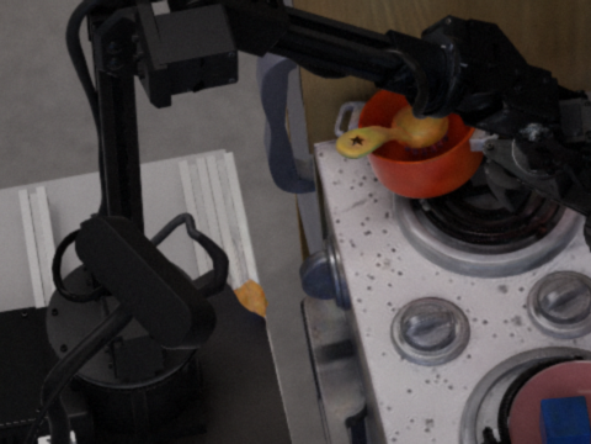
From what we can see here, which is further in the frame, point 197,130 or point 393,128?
point 197,130

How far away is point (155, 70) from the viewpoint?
157.4cm

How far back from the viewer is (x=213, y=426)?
188.6 cm

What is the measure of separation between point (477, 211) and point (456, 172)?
34 mm

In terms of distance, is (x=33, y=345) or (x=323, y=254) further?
(x=323, y=254)

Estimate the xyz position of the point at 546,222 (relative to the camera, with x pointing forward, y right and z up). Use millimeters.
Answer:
(2039, 174, 0)

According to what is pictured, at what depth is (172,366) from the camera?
1.817 metres

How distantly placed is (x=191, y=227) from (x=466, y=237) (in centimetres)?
24.1

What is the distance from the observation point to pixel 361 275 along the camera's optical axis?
6.708ft

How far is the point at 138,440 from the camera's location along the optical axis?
187.6 centimetres

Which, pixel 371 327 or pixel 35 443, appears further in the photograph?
pixel 371 327

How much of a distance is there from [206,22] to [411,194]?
0.479 metres

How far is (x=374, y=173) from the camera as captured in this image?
2.062m

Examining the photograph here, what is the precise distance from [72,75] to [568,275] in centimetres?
102.1

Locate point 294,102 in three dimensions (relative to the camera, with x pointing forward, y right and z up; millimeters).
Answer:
(2459, -1, 99)

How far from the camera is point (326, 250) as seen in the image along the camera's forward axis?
2.104 metres

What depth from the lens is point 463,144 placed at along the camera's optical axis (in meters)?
2.020
